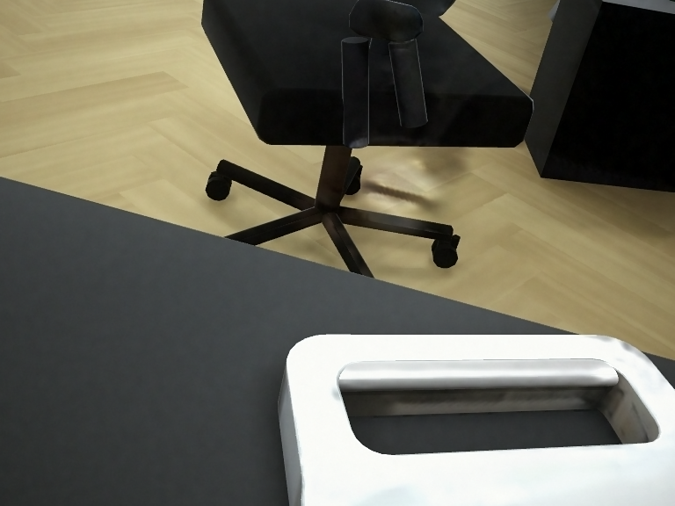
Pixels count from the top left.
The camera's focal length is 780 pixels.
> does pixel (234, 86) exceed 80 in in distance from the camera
no
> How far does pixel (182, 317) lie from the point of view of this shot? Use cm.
26.6 cm
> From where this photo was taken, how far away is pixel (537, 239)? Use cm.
183.5 cm
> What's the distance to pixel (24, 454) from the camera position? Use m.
0.209 m
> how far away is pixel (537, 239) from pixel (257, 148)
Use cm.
71.7 cm
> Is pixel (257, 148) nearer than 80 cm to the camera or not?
no
